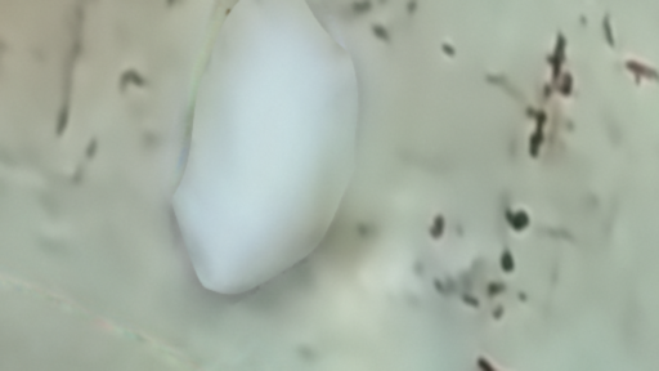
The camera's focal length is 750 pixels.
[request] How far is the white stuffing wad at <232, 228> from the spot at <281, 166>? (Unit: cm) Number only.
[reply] 5.6
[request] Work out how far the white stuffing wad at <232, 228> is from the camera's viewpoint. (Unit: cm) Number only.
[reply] 50.5
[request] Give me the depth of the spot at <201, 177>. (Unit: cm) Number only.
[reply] 52.1
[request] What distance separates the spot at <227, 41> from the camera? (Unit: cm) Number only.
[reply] 57.1
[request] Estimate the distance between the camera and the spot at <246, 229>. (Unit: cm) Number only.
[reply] 50.6
